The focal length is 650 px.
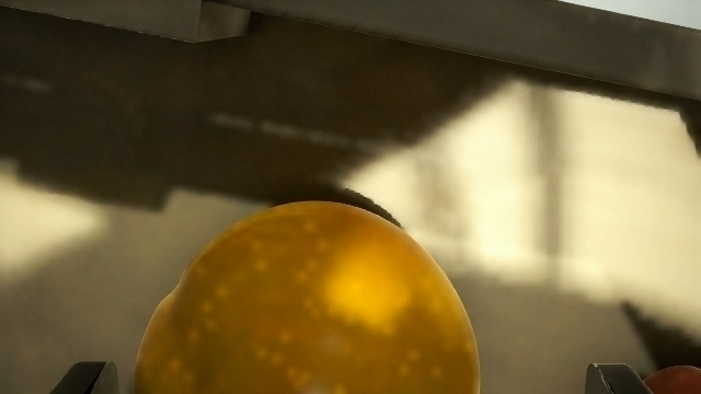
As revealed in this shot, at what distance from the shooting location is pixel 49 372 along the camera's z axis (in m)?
0.15

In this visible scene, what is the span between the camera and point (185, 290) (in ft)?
0.34

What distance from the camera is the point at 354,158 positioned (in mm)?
138

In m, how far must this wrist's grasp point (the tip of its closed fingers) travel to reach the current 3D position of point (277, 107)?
0.06

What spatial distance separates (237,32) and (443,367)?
0.223 ft

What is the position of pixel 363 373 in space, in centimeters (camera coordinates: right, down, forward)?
(0.2, 2.5, 9.3)

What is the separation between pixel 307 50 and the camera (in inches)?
5.19

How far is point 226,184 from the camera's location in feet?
0.46

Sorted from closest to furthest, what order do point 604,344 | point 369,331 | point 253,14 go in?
point 369,331 < point 253,14 < point 604,344

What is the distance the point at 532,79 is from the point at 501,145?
15 mm

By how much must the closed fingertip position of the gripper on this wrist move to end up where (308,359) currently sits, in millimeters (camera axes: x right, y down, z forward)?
(-6, -11, -35)

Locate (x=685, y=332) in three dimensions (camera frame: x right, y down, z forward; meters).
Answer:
(0.077, 0.031, 0.150)

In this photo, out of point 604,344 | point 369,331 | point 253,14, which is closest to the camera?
point 369,331

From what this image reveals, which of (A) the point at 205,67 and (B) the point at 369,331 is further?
(A) the point at 205,67

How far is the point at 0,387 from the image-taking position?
0.15 metres

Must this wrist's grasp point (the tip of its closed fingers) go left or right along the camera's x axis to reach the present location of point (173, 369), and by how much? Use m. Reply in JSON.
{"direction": "left", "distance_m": 0.027}

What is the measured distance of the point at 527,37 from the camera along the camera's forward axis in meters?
0.09

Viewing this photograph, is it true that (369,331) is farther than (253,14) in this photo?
No

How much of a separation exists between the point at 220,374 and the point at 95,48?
0.244 feet

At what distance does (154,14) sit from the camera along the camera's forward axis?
8.4 centimetres

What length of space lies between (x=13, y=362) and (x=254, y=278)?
85 millimetres

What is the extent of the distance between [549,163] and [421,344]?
5.9 cm

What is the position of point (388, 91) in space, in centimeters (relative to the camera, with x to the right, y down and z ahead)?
(0.8, -2.2, 13.4)

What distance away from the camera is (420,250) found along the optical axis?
11.4 centimetres

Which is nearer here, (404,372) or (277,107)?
(404,372)

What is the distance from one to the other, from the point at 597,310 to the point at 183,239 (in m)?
0.09

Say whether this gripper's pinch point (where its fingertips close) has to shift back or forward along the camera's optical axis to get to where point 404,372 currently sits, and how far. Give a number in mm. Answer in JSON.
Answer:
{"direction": "back", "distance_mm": 31}
